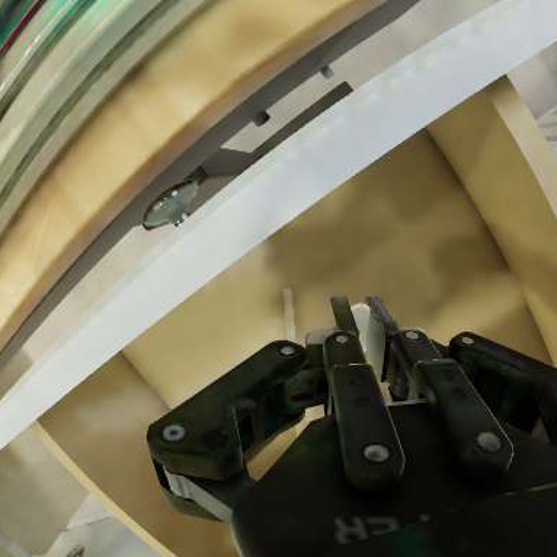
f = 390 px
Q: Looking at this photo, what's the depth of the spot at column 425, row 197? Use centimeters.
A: Around 20.8 cm.
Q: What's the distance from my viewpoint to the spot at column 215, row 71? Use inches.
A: 5.5 in, roughly.
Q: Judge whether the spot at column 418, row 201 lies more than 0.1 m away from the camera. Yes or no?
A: Yes.
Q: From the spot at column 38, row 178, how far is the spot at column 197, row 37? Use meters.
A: My estimate is 0.104 m.
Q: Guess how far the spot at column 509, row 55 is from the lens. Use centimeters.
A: 7.7 cm or so.
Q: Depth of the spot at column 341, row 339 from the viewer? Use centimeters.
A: Looks like 12.3 cm.
